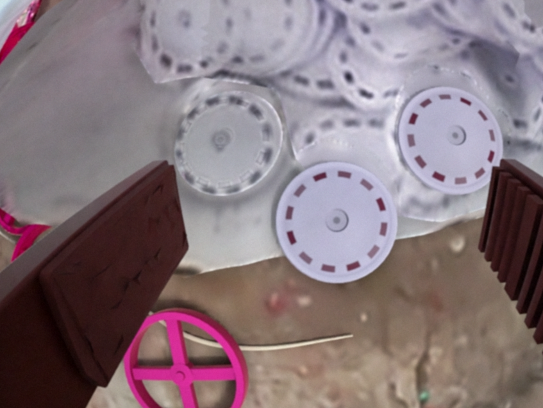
Q: Give the depth of the white disc at x=340, y=217 relative to the camera. (in cm) Leave out the unit.
A: 14.9
Q: Measured from the camera, is the spot at x=84, y=47 farther than the spot at x=252, y=76?
A: No.
Q: Tell me if the spot at x=200, y=90 is beyond 30 centimeters from the camera.
A: No.
Q: Tell me the distance between the white disc at x=340, y=217 and the spot at x=520, y=28. (in cm) Leave out the unit.
A: 12.0
Q: Need depth of the spot at x=520, y=28 from the camera. (in cm) Leave out the unit.
A: 12.1
